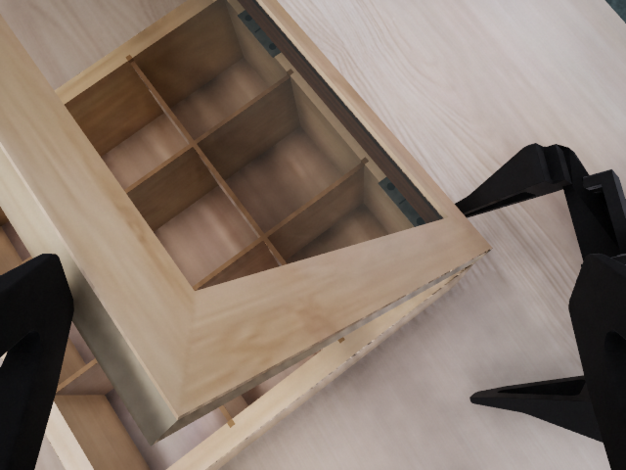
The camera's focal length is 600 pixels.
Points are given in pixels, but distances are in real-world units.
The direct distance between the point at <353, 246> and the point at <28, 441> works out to 12.2 centimeters.
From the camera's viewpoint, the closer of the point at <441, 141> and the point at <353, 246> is the point at <353, 246>.
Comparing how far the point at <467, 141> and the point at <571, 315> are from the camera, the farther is the point at <467, 141>.
